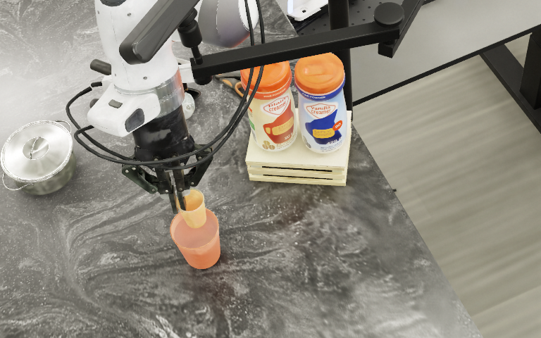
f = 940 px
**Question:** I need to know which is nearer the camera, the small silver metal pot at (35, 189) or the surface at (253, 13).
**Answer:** The surface at (253, 13).

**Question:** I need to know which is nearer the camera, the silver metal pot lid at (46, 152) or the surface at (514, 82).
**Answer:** The silver metal pot lid at (46, 152).

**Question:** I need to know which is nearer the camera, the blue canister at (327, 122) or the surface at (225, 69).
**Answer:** The surface at (225, 69).

